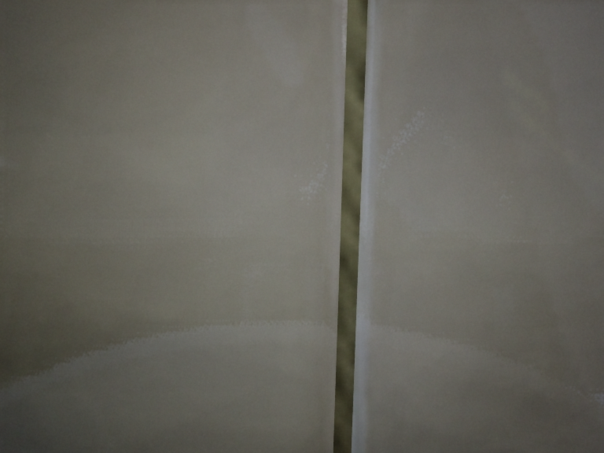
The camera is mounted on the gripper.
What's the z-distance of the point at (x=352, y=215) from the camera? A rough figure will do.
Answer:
8 centimetres.
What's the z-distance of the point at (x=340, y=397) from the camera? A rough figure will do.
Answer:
8 centimetres.
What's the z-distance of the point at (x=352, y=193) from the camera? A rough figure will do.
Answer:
8 centimetres.
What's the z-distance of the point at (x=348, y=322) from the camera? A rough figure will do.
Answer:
8 centimetres.
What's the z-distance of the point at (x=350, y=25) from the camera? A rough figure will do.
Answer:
8 centimetres.
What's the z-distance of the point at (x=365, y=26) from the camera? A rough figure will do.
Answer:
8 centimetres.
